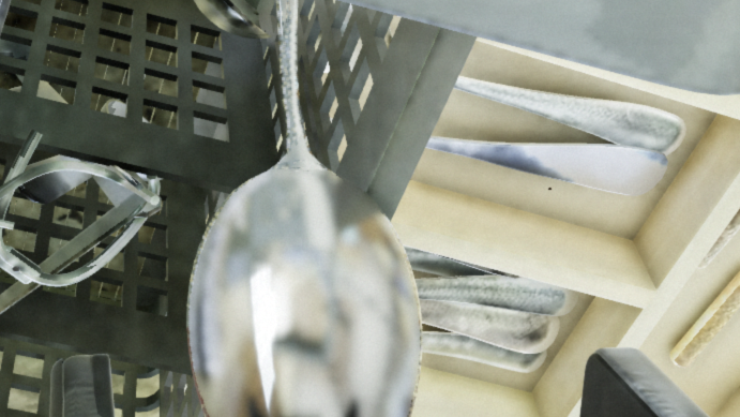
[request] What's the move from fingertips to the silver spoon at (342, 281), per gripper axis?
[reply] 0.007 m right, 0.004 m up and 0.035 m forward, gripper frame.
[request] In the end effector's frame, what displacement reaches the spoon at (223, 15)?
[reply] You'd move 0.002 m left, 0.032 m up and 0.150 m forward.
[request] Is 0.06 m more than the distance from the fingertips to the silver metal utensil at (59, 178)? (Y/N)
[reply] N
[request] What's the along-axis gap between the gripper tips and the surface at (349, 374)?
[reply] The surface at (349, 374) is 0.026 m ahead.
